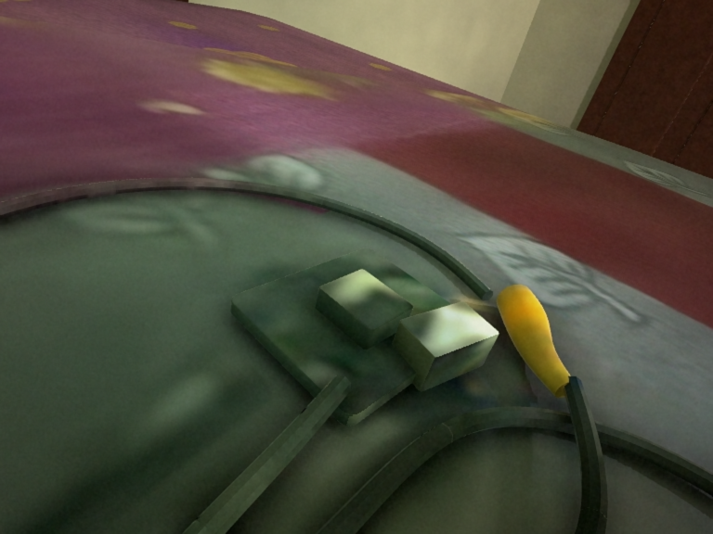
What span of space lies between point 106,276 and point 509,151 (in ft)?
0.915

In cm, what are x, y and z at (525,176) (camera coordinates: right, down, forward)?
(10.4, -5.6, 27.9)

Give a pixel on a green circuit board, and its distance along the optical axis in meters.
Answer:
(312, 308), 0.117 meters

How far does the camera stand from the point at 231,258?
0.137 m

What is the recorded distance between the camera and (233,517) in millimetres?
66

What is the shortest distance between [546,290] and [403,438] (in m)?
0.092

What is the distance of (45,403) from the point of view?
8.5cm

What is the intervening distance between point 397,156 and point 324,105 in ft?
0.288

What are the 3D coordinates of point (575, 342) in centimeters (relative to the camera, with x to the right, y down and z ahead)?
(6.7, 2.3, 14.0)

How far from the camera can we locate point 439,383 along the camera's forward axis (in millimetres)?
109

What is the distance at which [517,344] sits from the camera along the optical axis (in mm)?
125

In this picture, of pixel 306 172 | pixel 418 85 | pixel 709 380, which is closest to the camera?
pixel 709 380

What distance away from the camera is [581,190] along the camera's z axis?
0.922 feet

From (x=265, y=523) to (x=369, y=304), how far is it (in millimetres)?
53

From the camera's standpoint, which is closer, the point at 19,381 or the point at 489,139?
the point at 19,381

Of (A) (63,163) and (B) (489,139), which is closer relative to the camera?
(A) (63,163)

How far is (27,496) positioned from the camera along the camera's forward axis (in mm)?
72

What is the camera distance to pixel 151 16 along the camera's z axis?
0.434 m
